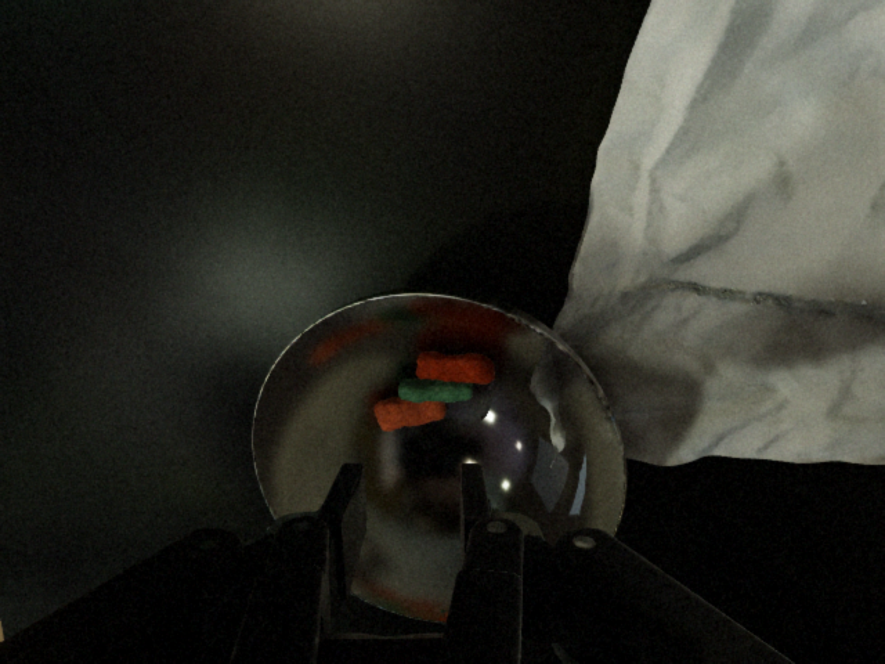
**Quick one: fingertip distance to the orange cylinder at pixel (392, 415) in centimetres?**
5.5 centimeters

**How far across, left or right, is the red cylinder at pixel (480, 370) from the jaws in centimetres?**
right: 2.4 centimeters

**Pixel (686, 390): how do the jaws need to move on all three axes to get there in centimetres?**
right: 10.0 centimeters / up: 2.3 centimeters / forward: 3.5 centimeters

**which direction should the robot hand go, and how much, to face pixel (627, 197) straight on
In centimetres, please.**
right: 6.8 centimeters / up: 9.1 centimeters

